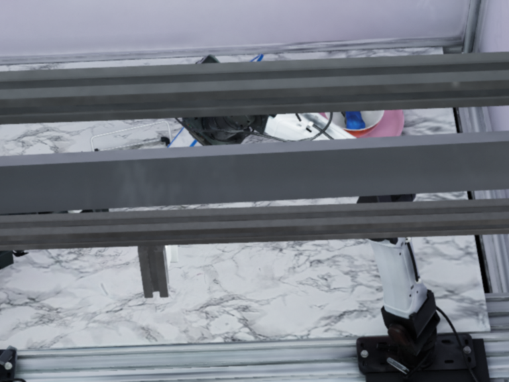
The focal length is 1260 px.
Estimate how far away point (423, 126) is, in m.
2.51
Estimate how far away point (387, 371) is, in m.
2.16
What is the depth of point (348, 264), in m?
2.32
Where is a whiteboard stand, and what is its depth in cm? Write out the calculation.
Pixel: (164, 140)
Edge pixels: (90, 138), (170, 132)
Size in the image = sqrt((170 - 90)^2 + (138 - 132)^2) = 80 px
True size: about 15.4 cm
Distance from the camera = focal length * true size / size in the image = 1260 * 15.4 / 80 = 242.6 cm
